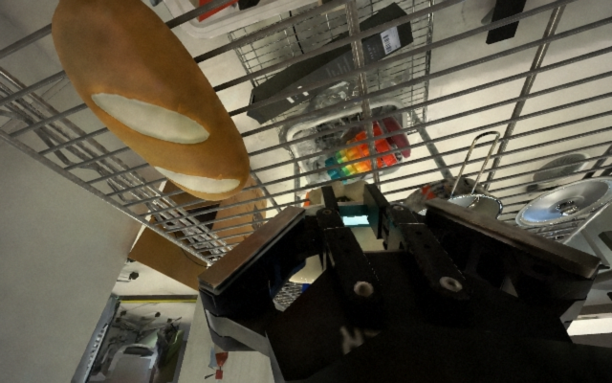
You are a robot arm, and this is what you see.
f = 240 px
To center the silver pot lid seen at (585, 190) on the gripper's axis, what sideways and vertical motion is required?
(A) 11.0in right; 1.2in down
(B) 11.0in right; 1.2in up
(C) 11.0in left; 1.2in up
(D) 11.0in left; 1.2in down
A
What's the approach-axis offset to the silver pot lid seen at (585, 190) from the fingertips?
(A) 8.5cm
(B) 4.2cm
A
